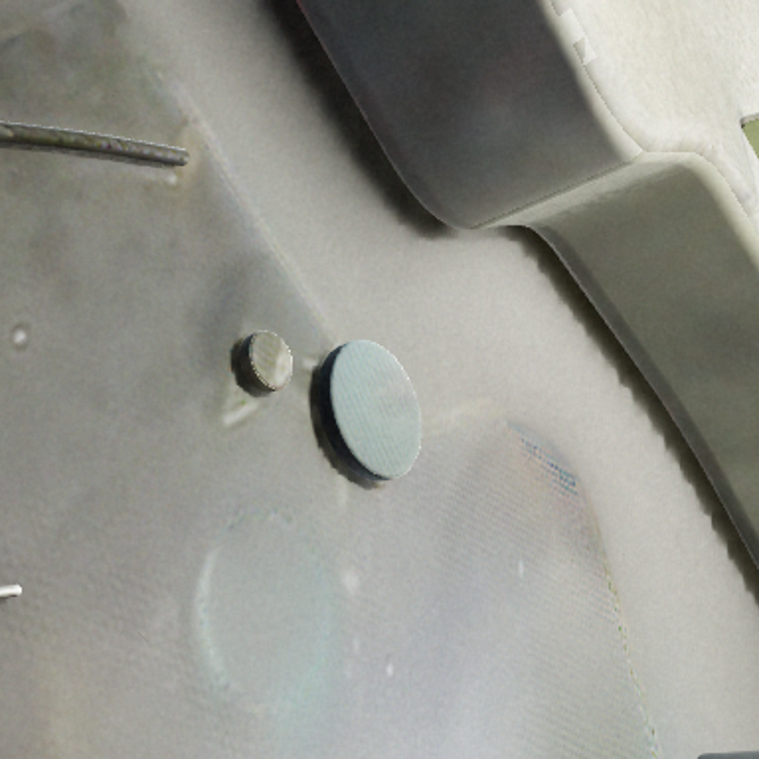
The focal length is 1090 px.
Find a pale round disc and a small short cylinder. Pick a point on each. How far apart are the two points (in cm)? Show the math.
Pale round disc: pixel (384, 404), depth ≈ 16.1 cm
Small short cylinder: pixel (275, 356), depth ≈ 14.6 cm
Offset in the image plane ≈ 1.6 cm
Depth offset = 16.1 − 14.6 = 1.5 cm
Distance = √(offset in the image plane² + depth offset²) = √(1.6² + 1.5²) = 2.2 cm
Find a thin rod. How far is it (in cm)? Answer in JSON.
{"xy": [165, 153], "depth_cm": 14.1}
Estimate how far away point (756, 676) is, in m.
0.25
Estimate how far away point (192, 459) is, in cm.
13.3
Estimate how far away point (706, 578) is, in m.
0.24
